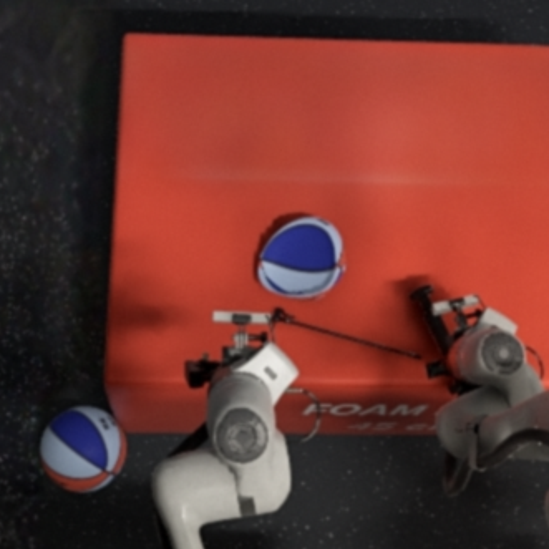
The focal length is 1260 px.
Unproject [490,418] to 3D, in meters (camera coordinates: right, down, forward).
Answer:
(0.323, 0.216, 1.882)

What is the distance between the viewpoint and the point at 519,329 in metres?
2.406

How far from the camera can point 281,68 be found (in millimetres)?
2572

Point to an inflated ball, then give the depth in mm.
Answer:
(87, 440), 2572 mm

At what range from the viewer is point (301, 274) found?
7.852 feet

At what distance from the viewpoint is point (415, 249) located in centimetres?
245.2

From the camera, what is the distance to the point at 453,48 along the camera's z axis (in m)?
2.601

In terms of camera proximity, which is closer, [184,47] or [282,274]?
[282,274]

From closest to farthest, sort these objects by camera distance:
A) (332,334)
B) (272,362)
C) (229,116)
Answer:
(272,362) < (332,334) < (229,116)

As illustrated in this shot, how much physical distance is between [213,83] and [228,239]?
13.35 inches

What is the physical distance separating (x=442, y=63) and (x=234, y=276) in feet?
2.072

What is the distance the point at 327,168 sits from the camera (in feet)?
8.212

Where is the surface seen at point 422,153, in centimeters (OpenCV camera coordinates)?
(29.7, -24.3, 252.0)

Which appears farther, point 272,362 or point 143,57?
point 143,57

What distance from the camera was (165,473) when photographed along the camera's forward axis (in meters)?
1.666

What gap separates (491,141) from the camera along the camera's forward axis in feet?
8.313

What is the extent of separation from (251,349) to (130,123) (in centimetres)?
87.6

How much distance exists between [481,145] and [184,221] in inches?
24.34
